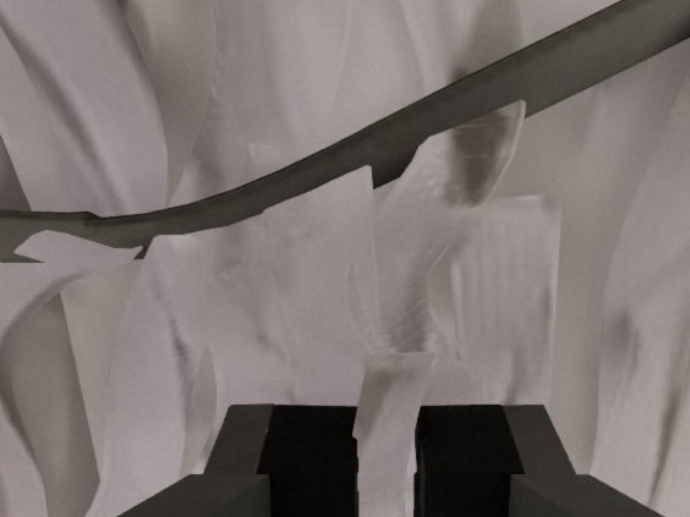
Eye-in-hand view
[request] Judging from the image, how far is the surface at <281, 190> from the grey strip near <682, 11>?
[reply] 40 mm
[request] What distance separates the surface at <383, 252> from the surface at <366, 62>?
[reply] 20 mm
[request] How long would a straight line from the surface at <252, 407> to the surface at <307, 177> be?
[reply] 28 mm
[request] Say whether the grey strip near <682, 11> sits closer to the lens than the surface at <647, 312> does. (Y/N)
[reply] Y
